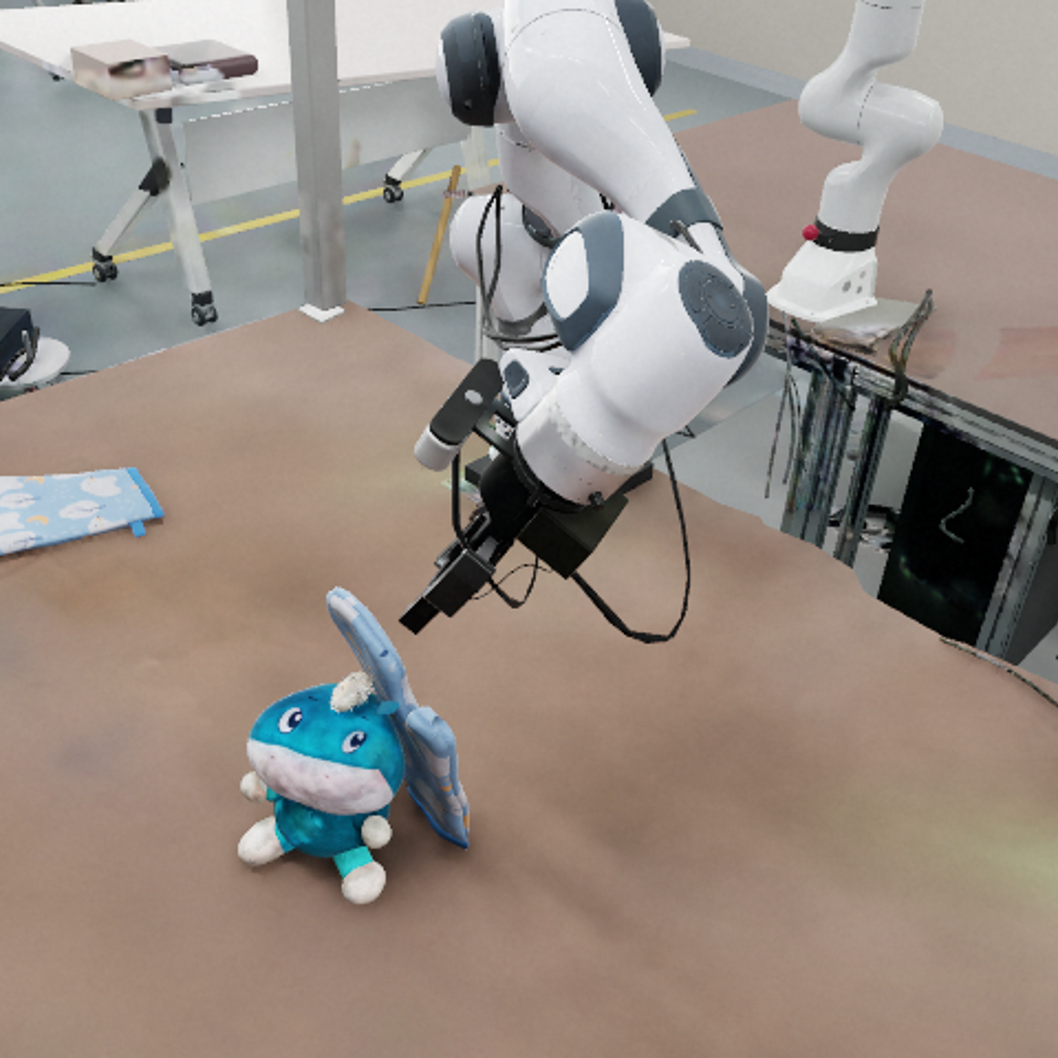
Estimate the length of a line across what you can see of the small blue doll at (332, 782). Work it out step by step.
Real span ≈ 12.3 cm
Opposite edges: (253, 768), (394, 793)
Span in the image = √((394 − 253)² + (793 − 768)²) = 143 px
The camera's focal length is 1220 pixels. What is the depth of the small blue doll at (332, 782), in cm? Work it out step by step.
Distance from the camera = focal length × real span / span in the image = 1220 × 12.3 / 143 = 104.9 cm
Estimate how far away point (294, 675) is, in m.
1.343
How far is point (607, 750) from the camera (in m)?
1.291
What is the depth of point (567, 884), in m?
1.144
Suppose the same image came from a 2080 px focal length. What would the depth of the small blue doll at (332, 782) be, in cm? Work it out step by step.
Distance from the camera = focal length × real span / span in the image = 2080 × 12.3 / 143 = 178.9 cm
